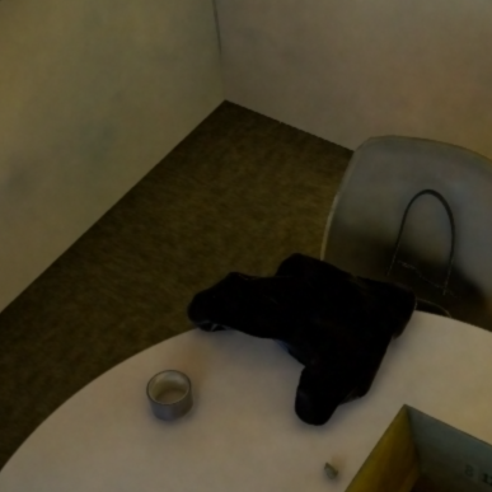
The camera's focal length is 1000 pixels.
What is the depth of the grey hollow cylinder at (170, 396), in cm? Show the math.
Physical size: about 10.2 cm
Edges: (164, 371), (176, 420)
Size in the image = sqrt((176 - 164)^2 + (420 - 371)^2) = 50 px
Depth = focal length * physical size / size in the image = 1000 * 10.2 / 50 = 204.0 cm
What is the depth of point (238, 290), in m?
2.031
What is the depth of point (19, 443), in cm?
283.0
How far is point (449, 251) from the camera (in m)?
2.260
